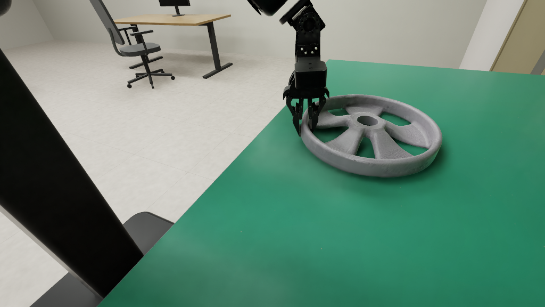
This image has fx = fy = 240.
the gray wheel @ (380,137) camera range:
49 centimetres
the surface at (317,228) camera depth:
36 centimetres
depth to the surface at (384,220):
37 centimetres
sensor-to-surface at (372,109) distance:
63 centimetres
